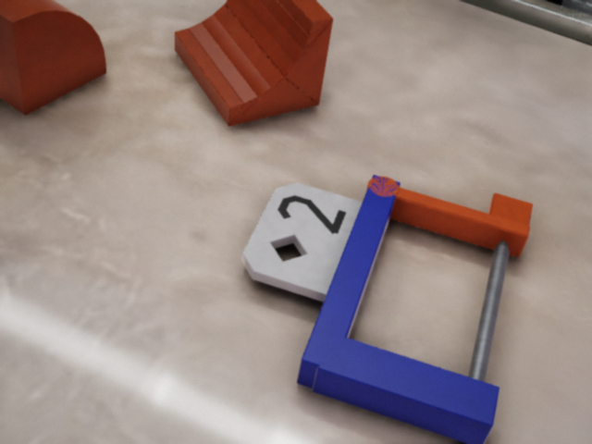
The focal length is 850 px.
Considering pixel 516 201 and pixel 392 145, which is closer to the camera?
pixel 516 201

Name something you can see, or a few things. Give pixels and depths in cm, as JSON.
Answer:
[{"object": "hollow moulding", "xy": [253, 38], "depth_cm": 33.6}]

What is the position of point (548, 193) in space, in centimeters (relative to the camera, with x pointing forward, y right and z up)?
(32.1, 9.5, 1.1)

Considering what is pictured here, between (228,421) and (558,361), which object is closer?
(228,421)

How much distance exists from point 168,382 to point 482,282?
4.33 inches

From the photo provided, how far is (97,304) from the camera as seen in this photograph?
0.259m

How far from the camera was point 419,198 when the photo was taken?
0.291m

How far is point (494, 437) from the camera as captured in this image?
0.242m

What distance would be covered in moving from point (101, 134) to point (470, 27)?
186mm

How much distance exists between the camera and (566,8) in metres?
0.413

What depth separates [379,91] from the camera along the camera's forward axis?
35.5 centimetres

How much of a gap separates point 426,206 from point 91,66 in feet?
0.464

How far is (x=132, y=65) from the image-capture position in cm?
34.7

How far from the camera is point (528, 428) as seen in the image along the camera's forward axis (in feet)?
0.806

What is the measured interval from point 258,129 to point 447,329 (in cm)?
11.0

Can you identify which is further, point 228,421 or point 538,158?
point 538,158

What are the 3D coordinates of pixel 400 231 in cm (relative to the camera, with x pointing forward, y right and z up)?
(29.7, 3.7, -0.3)

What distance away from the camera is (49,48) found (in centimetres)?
30.7
